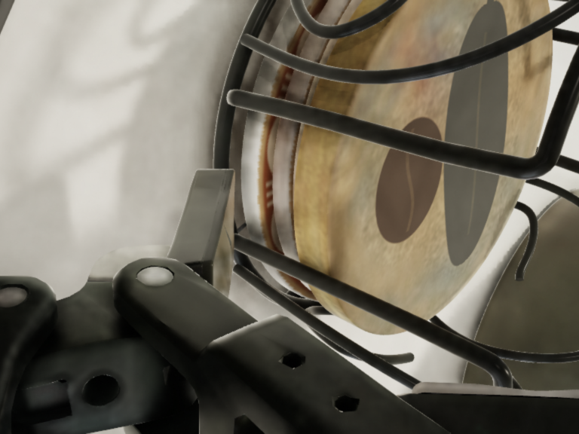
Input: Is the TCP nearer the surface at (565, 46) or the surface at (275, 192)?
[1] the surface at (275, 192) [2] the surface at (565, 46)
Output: [1] the surface at (275, 192)
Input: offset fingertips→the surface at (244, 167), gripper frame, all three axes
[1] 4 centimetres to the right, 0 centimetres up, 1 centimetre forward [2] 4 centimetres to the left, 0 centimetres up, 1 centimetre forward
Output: [2] 4 centimetres to the left, 0 centimetres up, 1 centimetre forward
